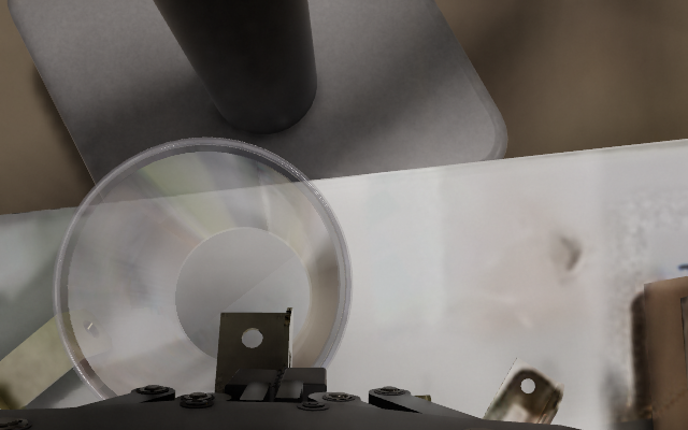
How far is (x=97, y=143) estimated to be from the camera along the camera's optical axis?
95.5 centimetres

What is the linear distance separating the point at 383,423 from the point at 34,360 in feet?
0.549

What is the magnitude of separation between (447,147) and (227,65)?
34.3 centimetres

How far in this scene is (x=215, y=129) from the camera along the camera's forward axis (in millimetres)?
957

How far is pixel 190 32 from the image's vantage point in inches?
25.16

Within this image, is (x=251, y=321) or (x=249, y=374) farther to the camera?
(x=251, y=321)

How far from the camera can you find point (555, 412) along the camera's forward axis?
243 mm

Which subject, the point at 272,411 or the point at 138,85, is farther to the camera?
the point at 138,85

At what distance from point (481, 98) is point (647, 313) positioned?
0.731 metres

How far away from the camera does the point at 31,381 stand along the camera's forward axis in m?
0.239

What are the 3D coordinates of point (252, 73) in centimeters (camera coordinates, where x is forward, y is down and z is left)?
(73.1, -13.0, 8.5)

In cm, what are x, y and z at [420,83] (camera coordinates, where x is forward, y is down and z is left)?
(96.4, -16.0, -9.4)

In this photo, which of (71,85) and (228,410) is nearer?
(228,410)

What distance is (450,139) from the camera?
954 mm

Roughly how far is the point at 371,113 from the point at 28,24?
0.437 metres

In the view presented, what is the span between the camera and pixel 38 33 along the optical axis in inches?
38.38

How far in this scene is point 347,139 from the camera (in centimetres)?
95.5
